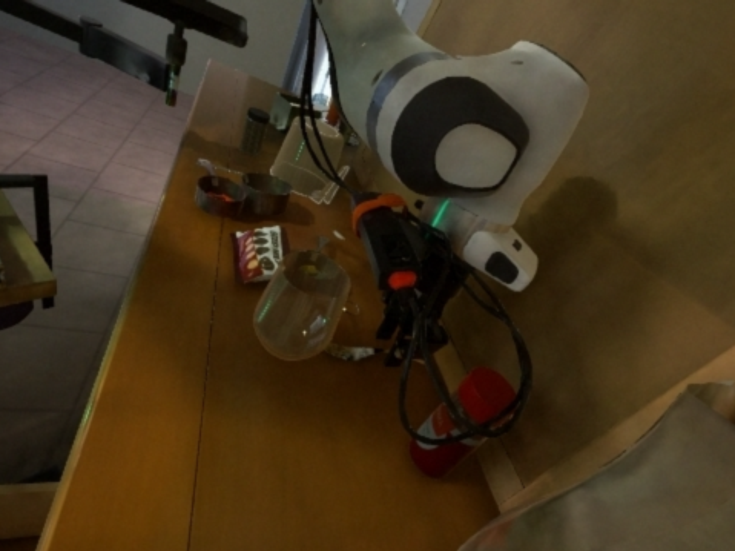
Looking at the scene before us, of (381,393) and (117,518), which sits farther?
(381,393)

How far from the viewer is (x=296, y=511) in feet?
1.051

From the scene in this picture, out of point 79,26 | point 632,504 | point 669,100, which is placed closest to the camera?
point 632,504

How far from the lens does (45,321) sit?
4.191ft

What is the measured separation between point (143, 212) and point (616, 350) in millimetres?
2050

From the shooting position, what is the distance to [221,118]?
884 millimetres

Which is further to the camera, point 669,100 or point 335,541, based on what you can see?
point 669,100

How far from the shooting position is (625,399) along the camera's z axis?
315 millimetres

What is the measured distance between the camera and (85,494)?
0.909 feet

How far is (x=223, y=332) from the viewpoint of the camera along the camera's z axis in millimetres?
431

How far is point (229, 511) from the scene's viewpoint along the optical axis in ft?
0.991

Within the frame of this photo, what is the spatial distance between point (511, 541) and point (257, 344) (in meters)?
0.310

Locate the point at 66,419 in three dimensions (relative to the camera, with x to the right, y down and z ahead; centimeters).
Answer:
(-82.9, 39.9, 108.9)

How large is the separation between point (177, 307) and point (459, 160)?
34.5cm

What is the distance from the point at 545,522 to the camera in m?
0.216

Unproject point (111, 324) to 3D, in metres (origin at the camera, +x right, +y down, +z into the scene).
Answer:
(-0.886, 0.170, 1.360)

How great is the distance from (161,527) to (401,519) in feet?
0.650
